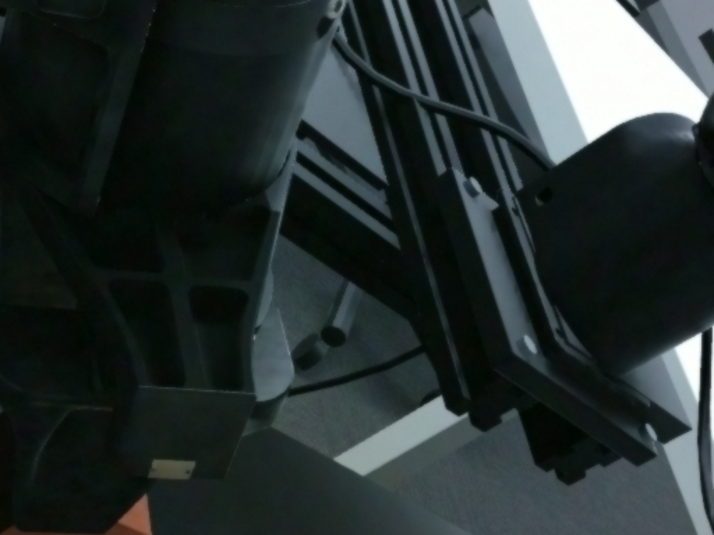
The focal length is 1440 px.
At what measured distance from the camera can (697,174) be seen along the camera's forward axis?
24.28 inches

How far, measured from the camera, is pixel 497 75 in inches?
82.13

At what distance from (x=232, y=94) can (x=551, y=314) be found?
1.357 ft

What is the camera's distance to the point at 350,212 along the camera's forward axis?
0.663 m

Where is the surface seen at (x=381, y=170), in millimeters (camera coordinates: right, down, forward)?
(11, -47, 707)

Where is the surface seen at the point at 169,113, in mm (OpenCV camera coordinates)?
(-31, -25, 237)

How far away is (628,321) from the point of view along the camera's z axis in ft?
2.070

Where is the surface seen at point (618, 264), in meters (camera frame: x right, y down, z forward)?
(0.110, -0.001, 0.627)

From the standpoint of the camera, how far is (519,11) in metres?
1.126

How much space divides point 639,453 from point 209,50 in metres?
0.491

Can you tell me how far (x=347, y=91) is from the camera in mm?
730

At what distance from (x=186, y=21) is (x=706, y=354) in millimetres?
467

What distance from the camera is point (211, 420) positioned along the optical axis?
22.7cm

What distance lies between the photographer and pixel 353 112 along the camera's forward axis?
0.720 meters

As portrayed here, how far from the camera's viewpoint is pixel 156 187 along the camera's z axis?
0.247 metres

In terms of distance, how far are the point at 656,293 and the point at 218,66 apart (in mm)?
420

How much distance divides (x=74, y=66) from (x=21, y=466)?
89 millimetres
